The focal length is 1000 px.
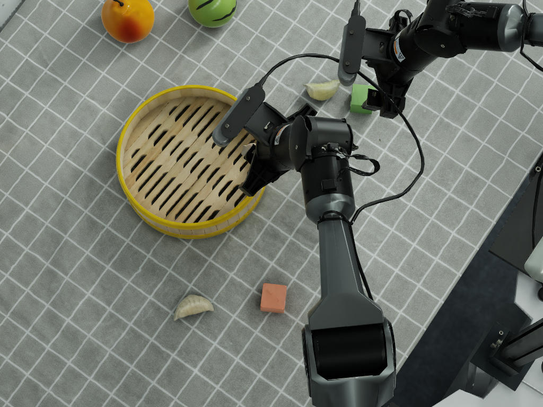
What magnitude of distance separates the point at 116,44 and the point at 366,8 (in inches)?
15.54

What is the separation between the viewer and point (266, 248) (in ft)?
4.802

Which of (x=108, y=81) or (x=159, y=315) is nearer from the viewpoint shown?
(x=159, y=315)

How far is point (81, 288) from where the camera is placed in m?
1.450

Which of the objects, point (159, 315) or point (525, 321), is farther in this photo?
point (525, 321)

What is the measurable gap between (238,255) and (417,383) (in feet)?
2.752

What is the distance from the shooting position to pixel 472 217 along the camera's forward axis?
4.827 feet

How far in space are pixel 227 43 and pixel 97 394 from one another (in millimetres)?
564

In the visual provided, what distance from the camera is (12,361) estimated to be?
142.6cm

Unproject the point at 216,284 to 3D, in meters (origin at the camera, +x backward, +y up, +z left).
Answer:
(-1.449, -0.118, 0.080)

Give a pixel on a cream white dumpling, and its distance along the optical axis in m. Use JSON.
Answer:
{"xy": [185, 309], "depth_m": 1.419}

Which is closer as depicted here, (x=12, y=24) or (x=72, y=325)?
(x=72, y=325)

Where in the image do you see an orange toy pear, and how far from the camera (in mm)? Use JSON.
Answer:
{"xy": [133, 29], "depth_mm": 1502}

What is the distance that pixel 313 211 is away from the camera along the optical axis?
111.9 centimetres

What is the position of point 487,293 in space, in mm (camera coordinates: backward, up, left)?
(-2201, -198, -476)

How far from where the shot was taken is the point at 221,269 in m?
1.456

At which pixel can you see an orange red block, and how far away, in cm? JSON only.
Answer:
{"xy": [277, 293], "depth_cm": 141.2}

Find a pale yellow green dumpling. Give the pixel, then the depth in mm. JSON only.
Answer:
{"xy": [326, 87], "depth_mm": 1506}

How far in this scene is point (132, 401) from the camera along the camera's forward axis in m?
1.409

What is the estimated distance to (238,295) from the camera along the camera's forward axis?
144.6cm

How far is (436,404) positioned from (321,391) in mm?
418

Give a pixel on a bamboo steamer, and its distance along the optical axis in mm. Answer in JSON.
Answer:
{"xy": [137, 135], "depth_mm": 1485}
